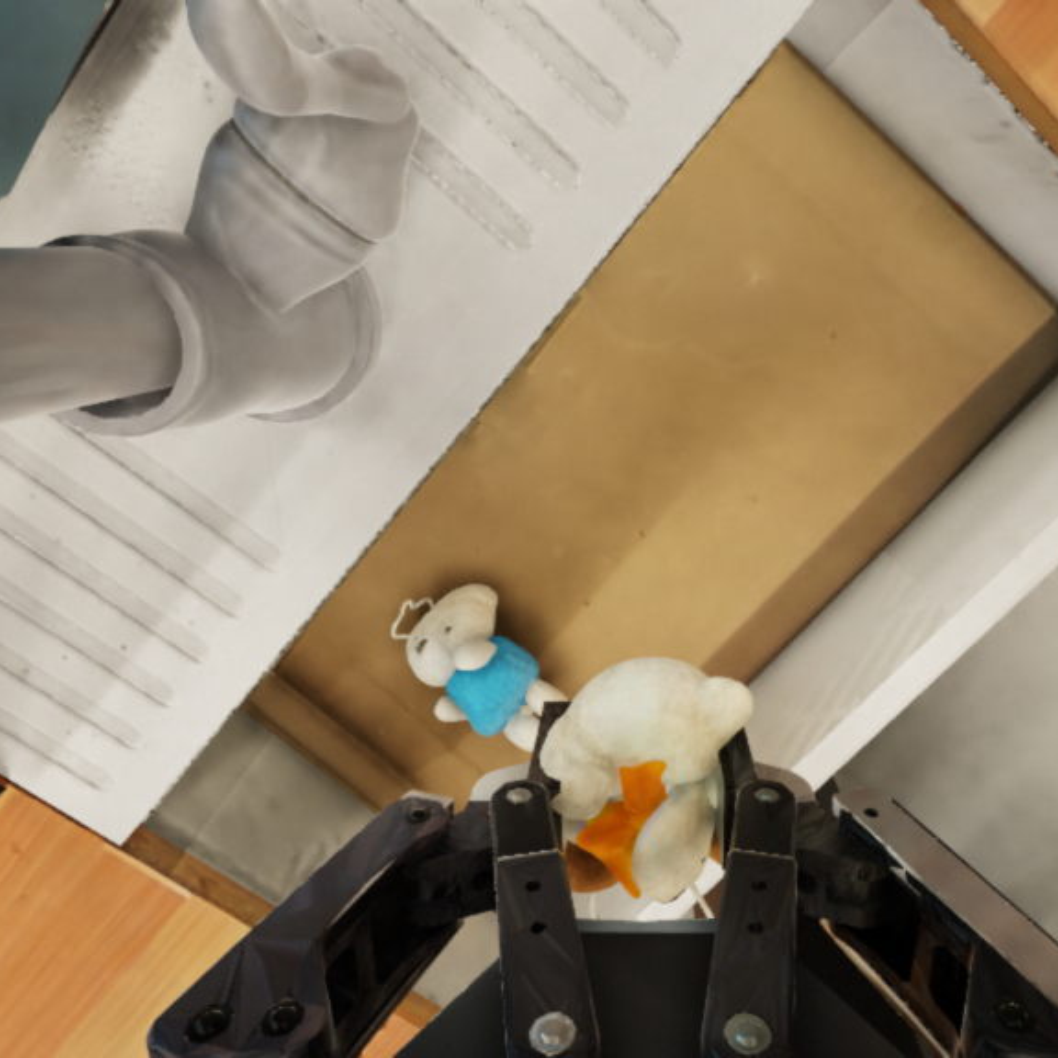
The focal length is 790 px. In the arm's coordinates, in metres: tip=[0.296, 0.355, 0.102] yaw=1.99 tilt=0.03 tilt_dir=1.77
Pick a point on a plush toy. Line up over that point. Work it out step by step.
Plush toy: at (478, 669)
Going straight down, the gripper lands at: (630, 572)
Offset right in the image: about -0.059 m
Offset up in the image: about -0.029 m
Image right, in the arm's axes = (cos(yaw), sin(yaw)) = (cos(1.99), sin(1.99)) = (-0.407, 0.913)
Image up, in the arm's axes = (-sin(yaw), cos(yaw)) = (-0.913, -0.407)
Move = offset right * image right + offset up * image up = -0.059 * (-0.407, 0.913) + (-0.029) * (-0.913, -0.407) = (0.050, -0.042) m
New position = tip + move = (0.296, 0.355) + (0.050, -0.042) = (0.346, 0.313) m
Length of the move = sqrt(0.050^2 + (-0.042)^2) = 0.065 m
Lined up before the move (within 0.02 m)? 0.065 >= 0.02, so no
